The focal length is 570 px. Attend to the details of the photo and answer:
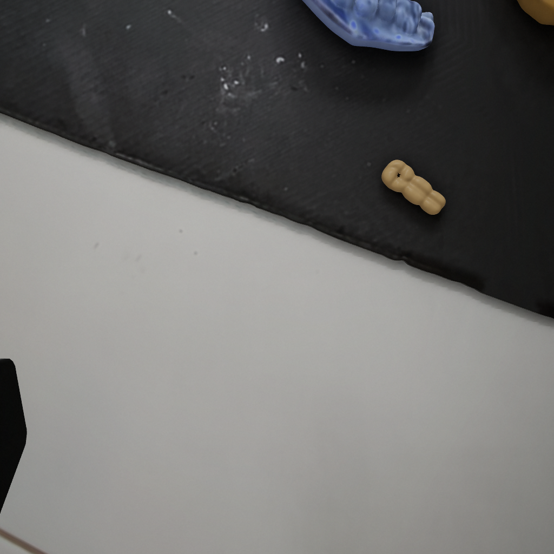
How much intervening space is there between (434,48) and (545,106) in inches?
1.81

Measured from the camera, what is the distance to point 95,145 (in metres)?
0.210

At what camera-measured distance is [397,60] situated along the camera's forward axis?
0.209m

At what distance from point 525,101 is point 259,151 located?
3.90 inches

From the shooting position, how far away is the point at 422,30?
0.641ft

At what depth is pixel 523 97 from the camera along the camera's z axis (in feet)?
0.687

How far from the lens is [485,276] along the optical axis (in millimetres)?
213

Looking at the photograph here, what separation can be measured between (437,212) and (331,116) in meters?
0.052

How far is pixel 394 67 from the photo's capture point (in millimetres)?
209

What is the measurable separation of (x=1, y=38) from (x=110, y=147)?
55 mm

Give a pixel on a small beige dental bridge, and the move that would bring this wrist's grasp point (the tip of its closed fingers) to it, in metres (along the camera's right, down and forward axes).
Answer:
(416, 191), offset (0.043, -0.047, 0.118)

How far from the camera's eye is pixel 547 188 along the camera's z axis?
0.692 ft

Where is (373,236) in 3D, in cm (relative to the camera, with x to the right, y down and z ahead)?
(3.6, -1.5, 21.2)

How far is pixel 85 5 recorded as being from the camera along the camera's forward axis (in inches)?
8.18

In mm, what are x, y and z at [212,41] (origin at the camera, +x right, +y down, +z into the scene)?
(-23, -85, 208)
